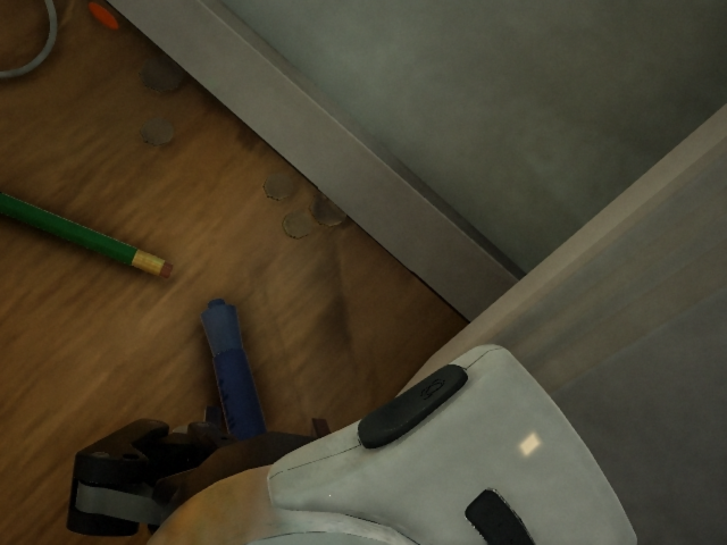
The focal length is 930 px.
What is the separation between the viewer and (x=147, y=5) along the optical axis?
1.675 feet

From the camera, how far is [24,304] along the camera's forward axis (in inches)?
17.39

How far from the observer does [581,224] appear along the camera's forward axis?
433 mm

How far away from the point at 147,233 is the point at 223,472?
9.39 inches

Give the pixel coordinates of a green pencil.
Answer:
[108,249]

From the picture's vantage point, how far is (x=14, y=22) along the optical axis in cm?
50.6

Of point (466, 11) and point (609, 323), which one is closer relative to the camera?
point (609, 323)

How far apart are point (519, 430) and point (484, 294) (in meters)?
0.280

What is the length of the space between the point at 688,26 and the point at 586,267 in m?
0.109

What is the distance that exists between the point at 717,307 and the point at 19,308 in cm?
31.9

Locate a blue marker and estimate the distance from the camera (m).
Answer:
(235,390), 0.441 m

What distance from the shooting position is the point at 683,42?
1.126ft

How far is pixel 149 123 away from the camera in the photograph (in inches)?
19.94

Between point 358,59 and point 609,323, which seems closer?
point 609,323

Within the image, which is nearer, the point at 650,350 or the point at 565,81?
the point at 650,350

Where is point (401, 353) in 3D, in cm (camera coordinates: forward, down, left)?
(50.0, 4.4, -2.0)

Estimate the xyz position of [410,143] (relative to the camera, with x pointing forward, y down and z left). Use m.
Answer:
(0.469, -0.065, -0.024)

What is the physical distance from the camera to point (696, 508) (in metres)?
0.317

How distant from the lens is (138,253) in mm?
463
